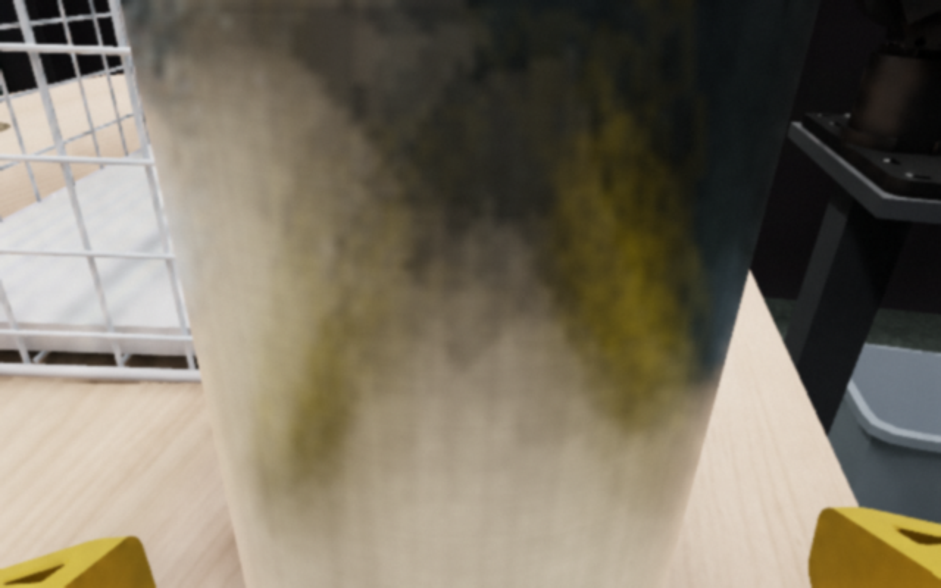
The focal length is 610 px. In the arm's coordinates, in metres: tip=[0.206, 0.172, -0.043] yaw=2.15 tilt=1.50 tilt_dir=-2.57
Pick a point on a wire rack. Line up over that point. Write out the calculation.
Wire rack: at (72, 372)
Going straight down, the gripper lands: below the image
Error right in the image ≈ -0.116 m
Error up in the image ≈ 0.089 m
Image right, in the arm's axes = (cos(yaw), sin(yaw)) = (cos(2.15), sin(2.15)) = (-0.547, 0.837)
Image up, in the arm's axes = (-sin(yaw), cos(yaw)) = (-0.837, -0.547)
Move = error right * image right + error up * image up = -0.116 * (-0.547, 0.837) + 0.089 * (-0.837, -0.547) = (-0.011, -0.146) m
Goal = tip + move = (0.206, 0.172) + (-0.011, -0.146) = (0.195, 0.026) m
Length of the move = sqrt((-0.011)^2 + (-0.146)^2) = 0.146 m
Lined up before moving (within 0.02 m)? 0.146 >= 0.02, so no
